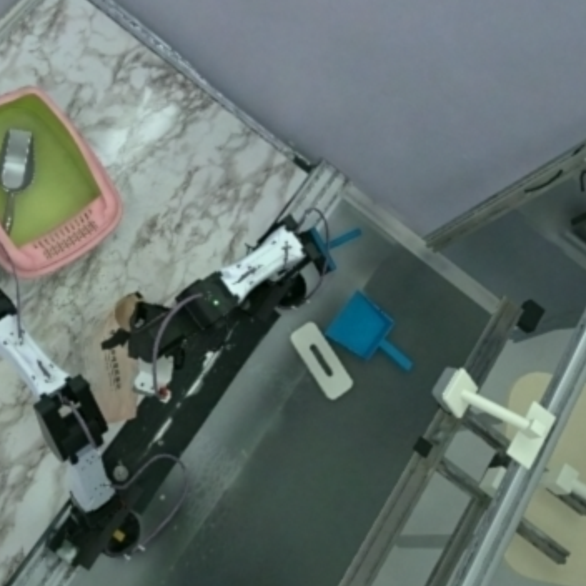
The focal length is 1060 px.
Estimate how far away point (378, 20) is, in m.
1.933
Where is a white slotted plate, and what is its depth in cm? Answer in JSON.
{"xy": [325, 383], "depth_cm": 225.8}
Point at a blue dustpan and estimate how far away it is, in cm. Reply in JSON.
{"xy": [352, 327], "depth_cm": 232.1}
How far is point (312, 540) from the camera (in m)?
2.154
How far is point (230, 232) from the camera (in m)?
2.315
